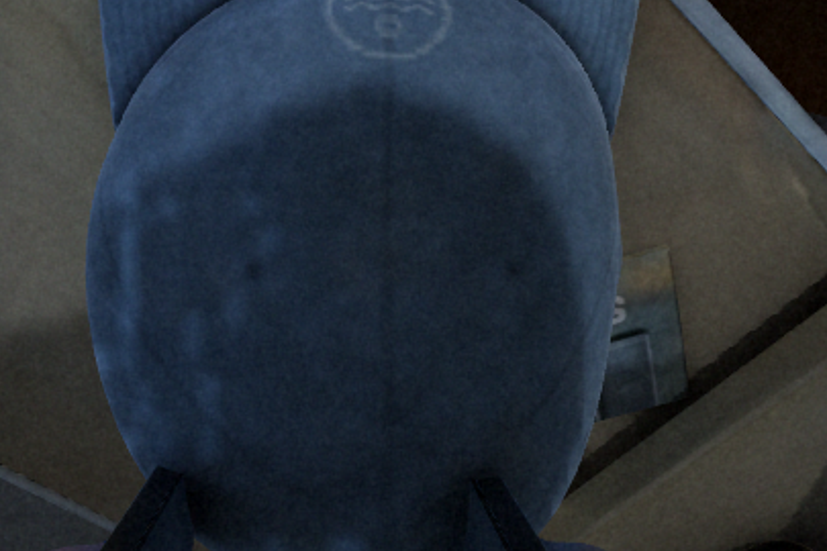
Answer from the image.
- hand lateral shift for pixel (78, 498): Left 12.7cm
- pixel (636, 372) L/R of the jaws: Right
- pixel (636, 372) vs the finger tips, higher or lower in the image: Higher
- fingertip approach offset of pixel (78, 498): 15.1cm
